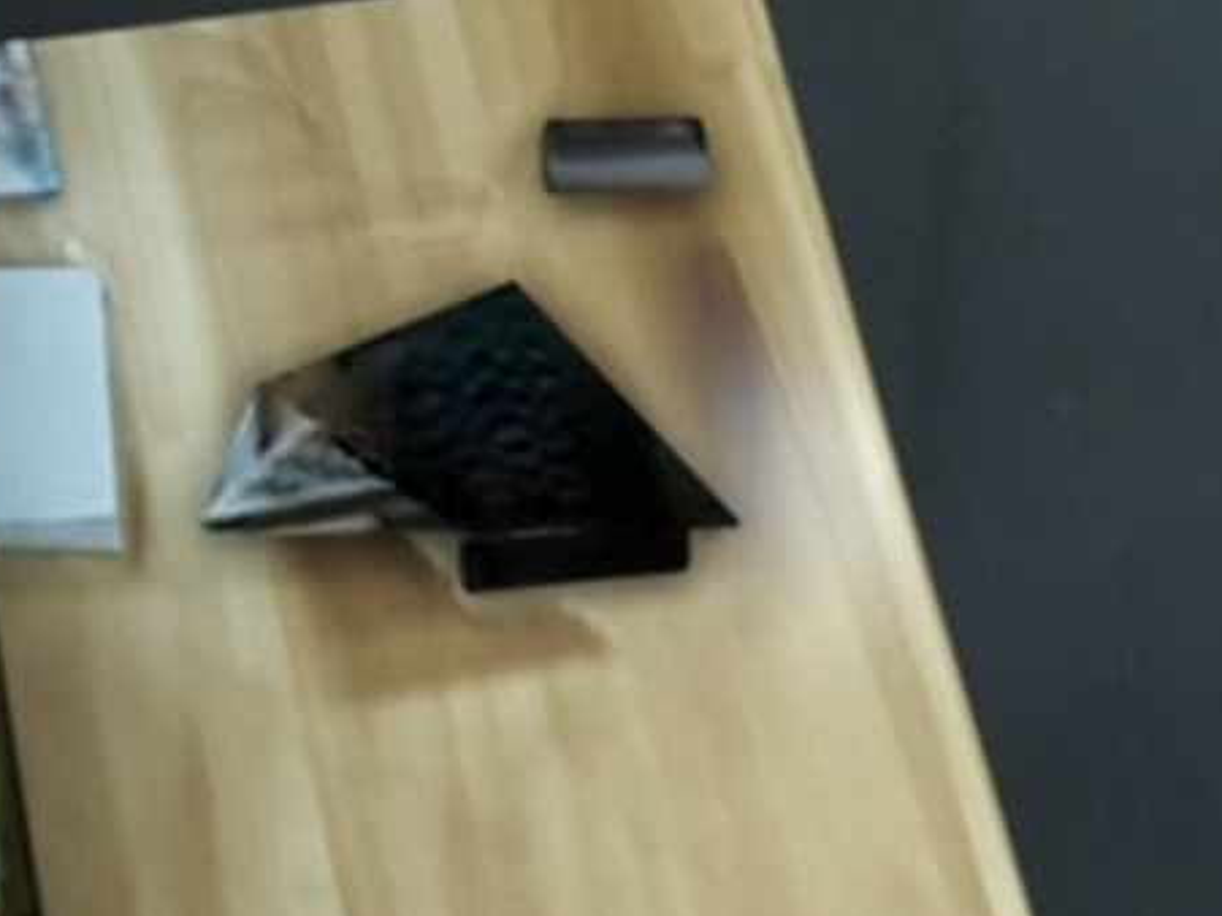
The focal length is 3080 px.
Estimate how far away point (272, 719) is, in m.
1.651
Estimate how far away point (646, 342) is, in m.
1.777
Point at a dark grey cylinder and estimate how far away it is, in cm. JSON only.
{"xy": [611, 169], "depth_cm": 177.7}
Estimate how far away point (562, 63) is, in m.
1.844
